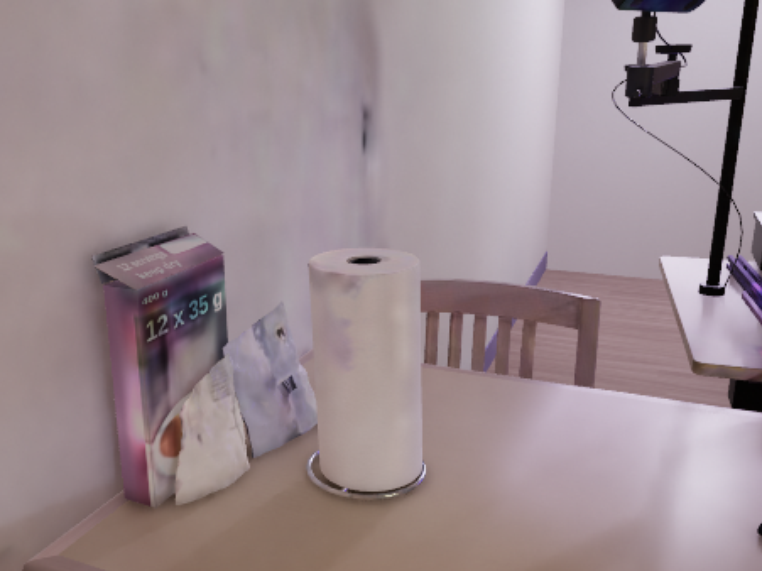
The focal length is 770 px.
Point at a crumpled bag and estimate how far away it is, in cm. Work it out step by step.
Location: (261, 353)
Endpoints: (250, 328), (288, 442)
Size in the image = √((288 − 250)² + (442 − 328)²) = 120 px
Physical size ≈ 17.6 cm
Depth = focal length × physical size ÷ size in the image = 770 × 17.6 ÷ 120 = 112.9 cm
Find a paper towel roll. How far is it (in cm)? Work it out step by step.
Location: (386, 453)
Endpoints: (363, 248), (366, 491)
Size in the image = √((366 − 363)² + (491 − 248)²) = 243 px
Physical size ≈ 29.8 cm
Depth = focal length × physical size ÷ size in the image = 770 × 29.8 ÷ 243 = 94.4 cm
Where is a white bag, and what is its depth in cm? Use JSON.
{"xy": [198, 473], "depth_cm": 94.7}
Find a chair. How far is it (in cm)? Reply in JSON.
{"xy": [580, 311], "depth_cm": 138.6}
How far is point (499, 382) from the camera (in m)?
1.282
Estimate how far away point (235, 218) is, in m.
1.196
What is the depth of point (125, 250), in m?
0.915
